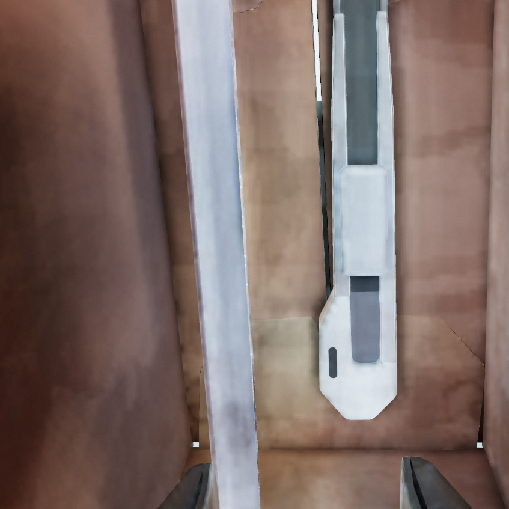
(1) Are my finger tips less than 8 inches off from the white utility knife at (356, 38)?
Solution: yes
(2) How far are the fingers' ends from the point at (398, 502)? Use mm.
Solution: 114 millimetres
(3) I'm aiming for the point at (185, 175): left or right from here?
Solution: left
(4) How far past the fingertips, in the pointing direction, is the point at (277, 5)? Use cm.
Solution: 11.7 centimetres
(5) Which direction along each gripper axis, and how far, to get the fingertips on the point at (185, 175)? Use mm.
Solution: 36 millimetres to the left, then 15 millimetres up, then 115 millimetres forward
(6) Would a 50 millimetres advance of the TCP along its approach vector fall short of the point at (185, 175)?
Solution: yes
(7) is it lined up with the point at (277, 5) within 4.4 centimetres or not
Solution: no
